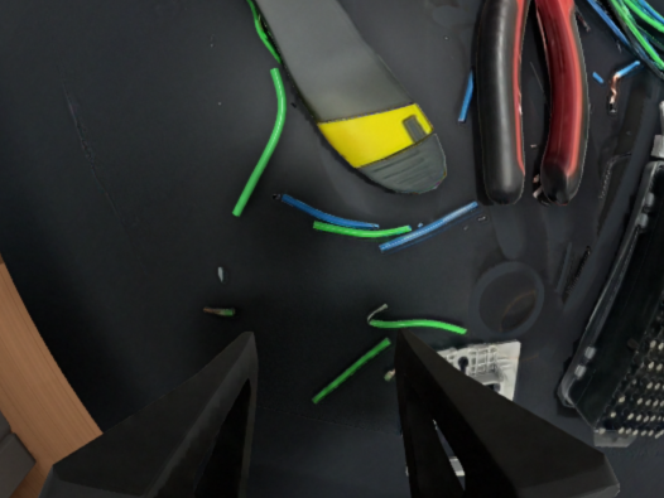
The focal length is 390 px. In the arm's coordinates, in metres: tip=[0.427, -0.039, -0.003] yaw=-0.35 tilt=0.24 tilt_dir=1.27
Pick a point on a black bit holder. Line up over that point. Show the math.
Black bit holder: at (652, 339)
Where the gripper would land: (325, 275)
Offset right in the image ≈ 0.166 m
Offset up in the image ≈ -0.021 m
Image right, in the arm's axes = (cos(yaw), sin(yaw)) = (cos(-0.35), sin(-0.35)) = (0.939, -0.343)
Image up, in the arm's axes = (-sin(yaw), cos(yaw)) = (0.343, 0.939)
Move = offset right × image right + offset up × image up = 0.166 × (0.939, -0.343) + (-0.021) × (0.343, 0.939) = (0.149, -0.077) m
New position = tip + move = (0.427, -0.039) + (0.149, -0.077) = (0.576, -0.116) m
Length of the move = √(0.149² + (-0.077)²) = 0.168 m
Lined up before the move (within 0.02 m)? 0.168 ≥ 0.02, so no
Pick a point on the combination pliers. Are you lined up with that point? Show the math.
Combination pliers: at (504, 97)
Where the gripper would land: (325, 275)
Offset right in the image ≈ 0.077 m
Offset up in the image ≈ 0.084 m
Image right, in the arm's axes = (cos(yaw), sin(yaw)) = (cos(-0.35), sin(-0.35)) = (0.939, -0.343)
Image up, in the arm's axes = (-sin(yaw), cos(yaw)) = (0.343, 0.939)
Move = offset right × image right + offset up × image up = 0.077 × (0.939, -0.343) + 0.084 × (0.343, 0.939) = (0.101, 0.052) m
New position = tip + move = (0.427, -0.039) + (0.101, 0.052) = (0.528, 0.013) m
Length of the move = √(0.101² + 0.052²) = 0.114 m
Lined up (within 0.02 m)? 0.114 ≥ 0.02, so no
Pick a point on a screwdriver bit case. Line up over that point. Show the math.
Screwdriver bit case: at (643, 196)
Where the gripper would land: (325, 275)
Offset right in the image ≈ 0.180 m
Offset up in the image ≈ 0.047 m
Image right, in the arm's axes = (cos(yaw), sin(yaw)) = (cos(-0.35), sin(-0.35)) = (0.939, -0.343)
Image up, in the arm's axes = (-sin(yaw), cos(yaw)) = (0.343, 0.939)
Move = offset right × image right + offset up × image up = 0.180 × (0.939, -0.343) + 0.047 × (0.343, 0.939) = (0.185, -0.018) m
New position = tip + move = (0.427, -0.039) + (0.185, -0.018) = (0.612, -0.057) m
Length of the move = √(0.185² + (-0.018)²) = 0.186 m
Lined up before the move (within 0.02 m)? 0.186 ≥ 0.02, so no
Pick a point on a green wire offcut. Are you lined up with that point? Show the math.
Green wire offcut: at (386, 342)
Where the gripper would land: (325, 275)
Offset right in the image ≈ 0.031 m
Offset up in the image ≈ -0.035 m
Image right, in the arm's axes = (cos(yaw), sin(yaw)) = (cos(-0.35), sin(-0.35)) = (0.939, -0.343)
Image up, in the arm's axes = (-sin(yaw), cos(yaw)) = (0.343, 0.939)
Move = offset right × image right + offset up × image up = 0.031 × (0.939, -0.343) + (-0.035) × (0.343, 0.939) = (0.017, -0.043) m
New position = tip + move = (0.427, -0.039) + (0.017, -0.043) = (0.444, -0.082) m
Length of the move = √(0.017² + (-0.043)²) = 0.046 m
Lined up (within 0.02 m)? 0.046 ≥ 0.02, so no
